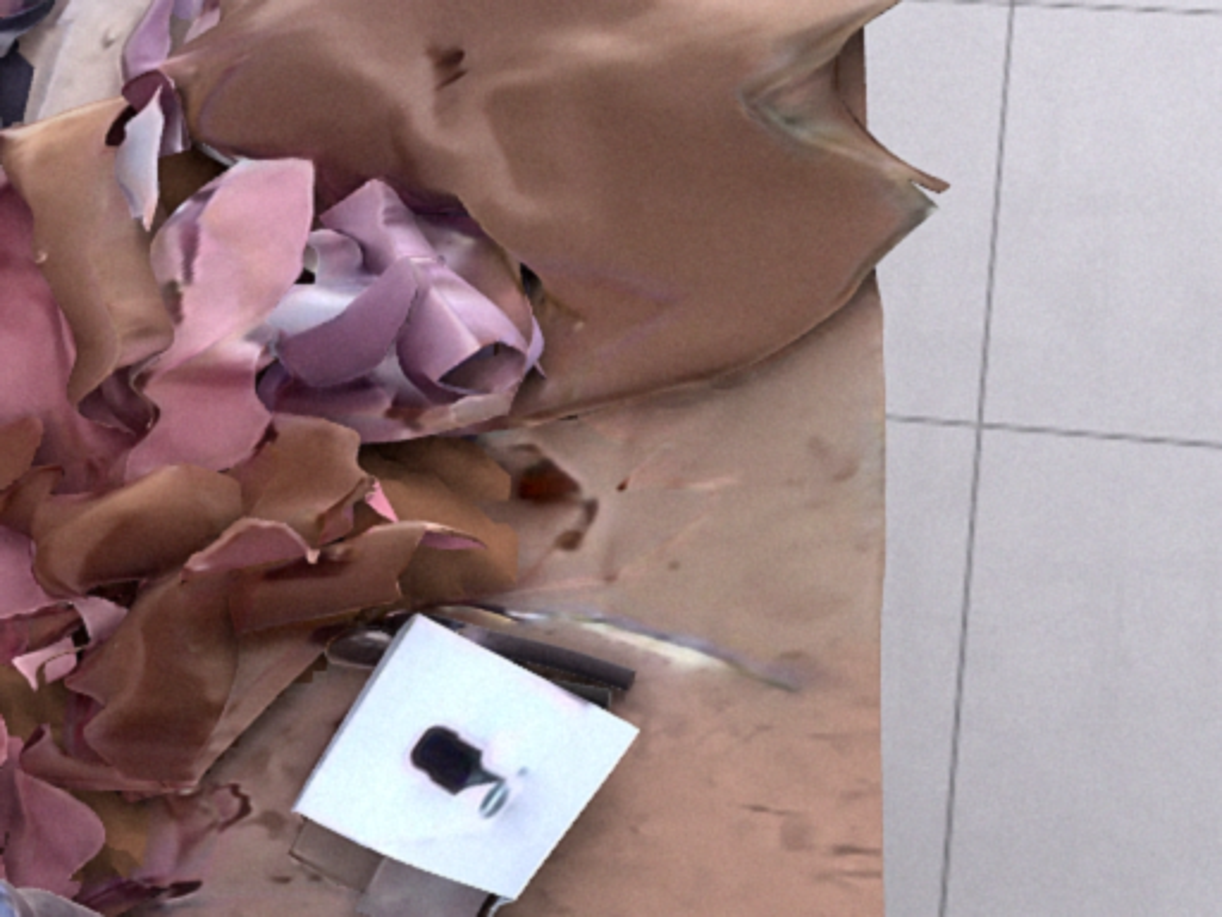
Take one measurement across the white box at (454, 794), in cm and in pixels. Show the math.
Physical size ≈ 12.1 cm
Opposite edges: (341, 725), (549, 852)
Size in the image = √((549 - 341)² + (852 - 725)²) = 244 px
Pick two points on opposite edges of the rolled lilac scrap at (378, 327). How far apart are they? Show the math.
Physical size ≈ 9.7 cm
Opposite edges: (313, 386), (447, 265)
Size in the image = √((447 - 313)² + (386 - 265)²) = 181 px
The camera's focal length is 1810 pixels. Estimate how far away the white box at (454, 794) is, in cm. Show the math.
Distance from the camera = focal length × physical size / size in the image = 1810 × 12.1 / 244 = 89.8 cm
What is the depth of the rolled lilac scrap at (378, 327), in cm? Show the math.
Distance from the camera = focal length × physical size / size in the image = 1810 × 9.7 / 181 = 97.0 cm
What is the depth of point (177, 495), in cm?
91.5
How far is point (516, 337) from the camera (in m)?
0.97
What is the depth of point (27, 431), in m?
0.99
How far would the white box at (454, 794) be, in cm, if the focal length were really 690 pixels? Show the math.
Distance from the camera = focal length × physical size / size in the image = 690 × 12.1 / 244 = 34.2 cm
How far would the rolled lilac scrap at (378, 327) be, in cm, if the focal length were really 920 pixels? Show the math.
Distance from the camera = focal length × physical size / size in the image = 920 × 9.7 / 181 = 49.3 cm
